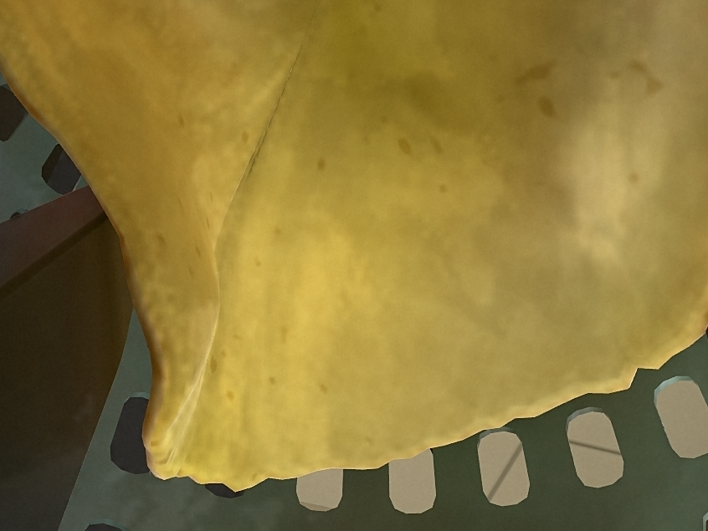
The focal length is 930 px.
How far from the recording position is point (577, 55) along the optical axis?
0.113 meters

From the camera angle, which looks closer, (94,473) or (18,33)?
(18,33)

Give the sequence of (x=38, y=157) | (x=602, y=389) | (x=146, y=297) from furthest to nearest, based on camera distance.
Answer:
(x=38, y=157)
(x=602, y=389)
(x=146, y=297)

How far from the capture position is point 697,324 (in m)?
0.108

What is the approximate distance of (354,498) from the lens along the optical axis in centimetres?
19.5

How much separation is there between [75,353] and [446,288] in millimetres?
50

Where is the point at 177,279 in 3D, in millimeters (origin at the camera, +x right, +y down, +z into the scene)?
(-18, 1, 93)

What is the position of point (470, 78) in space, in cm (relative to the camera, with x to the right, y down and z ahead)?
(1.5, -2.4, 11.8)

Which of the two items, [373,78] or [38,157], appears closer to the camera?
[373,78]

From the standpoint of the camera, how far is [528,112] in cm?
11.7

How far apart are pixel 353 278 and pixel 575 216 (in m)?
0.030

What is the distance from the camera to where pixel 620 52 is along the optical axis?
109 millimetres

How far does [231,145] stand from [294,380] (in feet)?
0.110

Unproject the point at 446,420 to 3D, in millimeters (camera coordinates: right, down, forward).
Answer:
(12, 20, 120)

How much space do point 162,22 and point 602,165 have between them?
0.184 ft

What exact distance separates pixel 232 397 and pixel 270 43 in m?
0.047

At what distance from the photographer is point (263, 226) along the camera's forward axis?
12.4 cm

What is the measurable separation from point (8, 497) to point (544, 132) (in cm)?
7.5

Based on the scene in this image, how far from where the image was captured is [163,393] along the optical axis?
9.3 centimetres

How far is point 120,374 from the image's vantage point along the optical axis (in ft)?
0.654

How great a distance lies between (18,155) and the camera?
0.702 feet

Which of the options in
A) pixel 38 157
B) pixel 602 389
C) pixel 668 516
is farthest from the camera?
pixel 38 157

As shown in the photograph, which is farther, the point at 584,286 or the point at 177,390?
the point at 584,286
